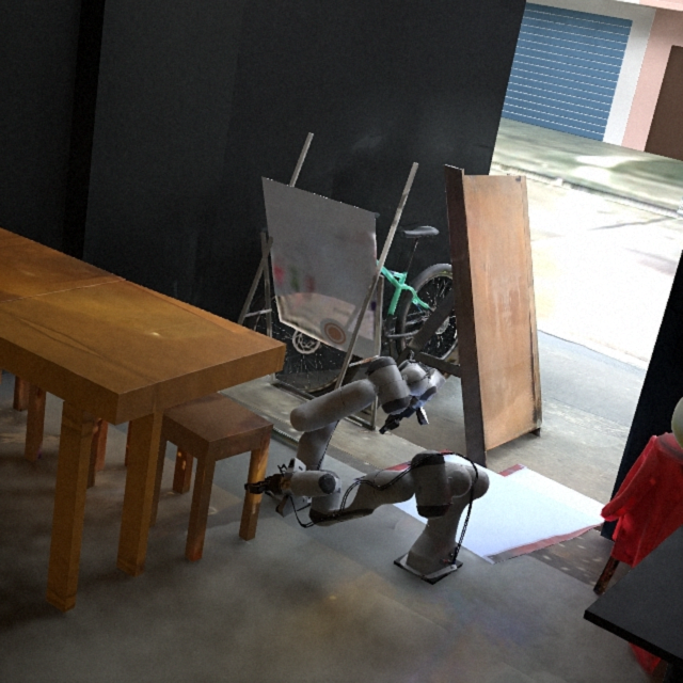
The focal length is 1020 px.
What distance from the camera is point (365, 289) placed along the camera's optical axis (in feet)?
14.388

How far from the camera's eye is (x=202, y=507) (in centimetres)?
339.1

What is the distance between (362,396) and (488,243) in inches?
69.42

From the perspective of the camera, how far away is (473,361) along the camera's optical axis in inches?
201.17

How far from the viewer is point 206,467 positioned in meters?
3.340

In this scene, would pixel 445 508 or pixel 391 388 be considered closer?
pixel 445 508

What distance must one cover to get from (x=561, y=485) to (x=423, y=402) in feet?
4.142

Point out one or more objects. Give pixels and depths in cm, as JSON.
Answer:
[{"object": "green bicycle", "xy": [402, 322], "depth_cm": 601.9}, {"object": "wooden stool", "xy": [183, 467], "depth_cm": 383.9}, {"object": "brown wooden board", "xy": [504, 253], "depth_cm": 533.8}]

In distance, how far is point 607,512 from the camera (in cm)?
364.9

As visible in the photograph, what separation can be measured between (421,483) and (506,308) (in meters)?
2.263

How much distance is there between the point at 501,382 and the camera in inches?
208.40

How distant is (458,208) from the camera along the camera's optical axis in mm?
5051

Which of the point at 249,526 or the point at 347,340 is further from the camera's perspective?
the point at 347,340

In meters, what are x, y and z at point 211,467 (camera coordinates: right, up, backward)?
(-0.425, -0.415, -3.360)

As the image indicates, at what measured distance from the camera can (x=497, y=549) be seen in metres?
3.882

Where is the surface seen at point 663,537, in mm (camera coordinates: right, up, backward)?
(1064, -647, -3388)

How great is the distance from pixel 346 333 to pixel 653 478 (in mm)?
1617

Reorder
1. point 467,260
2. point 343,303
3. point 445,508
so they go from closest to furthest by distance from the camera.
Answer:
point 445,508 < point 343,303 < point 467,260
